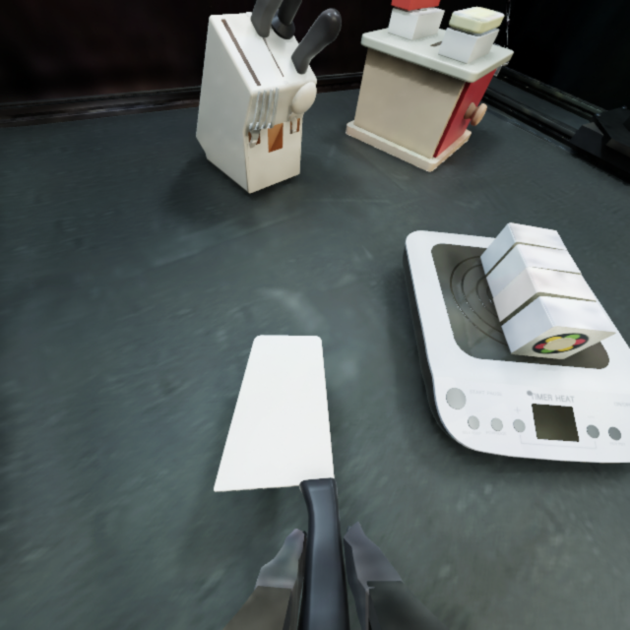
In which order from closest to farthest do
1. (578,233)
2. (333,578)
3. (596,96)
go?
(333,578) → (578,233) → (596,96)

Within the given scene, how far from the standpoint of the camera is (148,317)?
0.21m

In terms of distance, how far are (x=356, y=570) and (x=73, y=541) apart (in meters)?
0.15

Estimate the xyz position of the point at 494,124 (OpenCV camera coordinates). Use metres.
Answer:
(0.330, -0.350, 0.500)

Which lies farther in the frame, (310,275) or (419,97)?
(419,97)

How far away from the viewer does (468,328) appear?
19.5cm

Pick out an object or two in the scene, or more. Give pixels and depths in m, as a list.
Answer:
- black handled cleaver (279, 387): 0.143 m
- white sushi slice (516, 262): 0.191 m
- white sushi roll (555, 318): 0.157 m
- rice block (455, 43): 0.294 m
- knife (323, 24): 0.198 m

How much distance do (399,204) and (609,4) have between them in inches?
25.45

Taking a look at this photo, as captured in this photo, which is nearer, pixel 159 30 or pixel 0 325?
pixel 0 325

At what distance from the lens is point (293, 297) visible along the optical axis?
0.24m

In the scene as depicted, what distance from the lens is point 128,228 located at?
0.27m

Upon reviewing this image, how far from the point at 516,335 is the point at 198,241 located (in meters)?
0.28

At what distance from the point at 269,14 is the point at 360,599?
0.35m

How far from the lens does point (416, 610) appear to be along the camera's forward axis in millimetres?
70

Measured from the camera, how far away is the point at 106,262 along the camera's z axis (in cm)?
24.2

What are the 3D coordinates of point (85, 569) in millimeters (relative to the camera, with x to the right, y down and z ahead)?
(-114, 126, 135)

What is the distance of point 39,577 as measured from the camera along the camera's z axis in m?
0.13

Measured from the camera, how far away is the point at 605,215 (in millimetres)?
363
